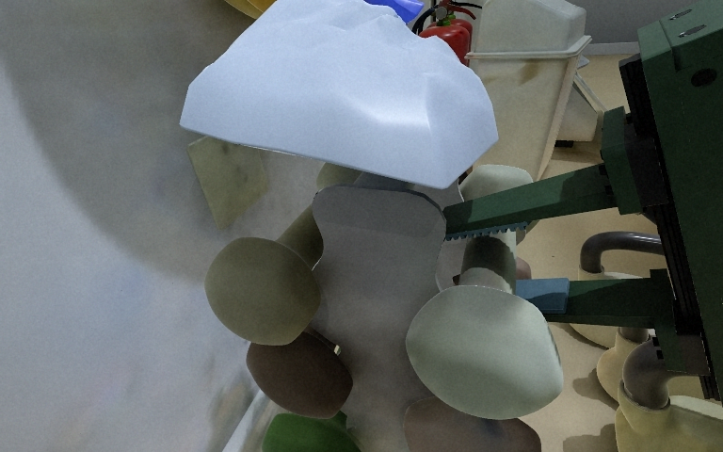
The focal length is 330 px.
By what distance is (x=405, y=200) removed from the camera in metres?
0.131

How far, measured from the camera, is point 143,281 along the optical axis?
251 millimetres

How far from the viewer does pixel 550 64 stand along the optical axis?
0.701 metres

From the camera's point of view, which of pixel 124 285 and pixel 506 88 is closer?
pixel 124 285

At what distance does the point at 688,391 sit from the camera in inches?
15.21

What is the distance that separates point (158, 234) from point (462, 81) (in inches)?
9.60

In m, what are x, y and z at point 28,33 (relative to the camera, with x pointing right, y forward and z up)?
(-0.173, 0.173, 0.100)

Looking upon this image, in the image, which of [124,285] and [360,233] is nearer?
[360,233]

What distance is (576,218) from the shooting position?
0.790 m

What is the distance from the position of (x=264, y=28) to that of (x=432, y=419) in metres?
0.191

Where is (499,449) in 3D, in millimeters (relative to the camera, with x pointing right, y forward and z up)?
(63, 153, -103)

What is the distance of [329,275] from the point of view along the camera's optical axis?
0.171m

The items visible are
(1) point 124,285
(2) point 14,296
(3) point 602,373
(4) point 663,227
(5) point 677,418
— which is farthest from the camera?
(3) point 602,373

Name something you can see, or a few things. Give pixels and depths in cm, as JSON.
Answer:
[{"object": "pale dumbbell", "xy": [477, 363], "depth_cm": 11.3}]

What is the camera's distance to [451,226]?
0.163m

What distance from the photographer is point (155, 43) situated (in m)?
0.238

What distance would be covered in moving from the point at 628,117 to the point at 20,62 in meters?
0.283

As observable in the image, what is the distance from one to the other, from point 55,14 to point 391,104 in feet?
0.685
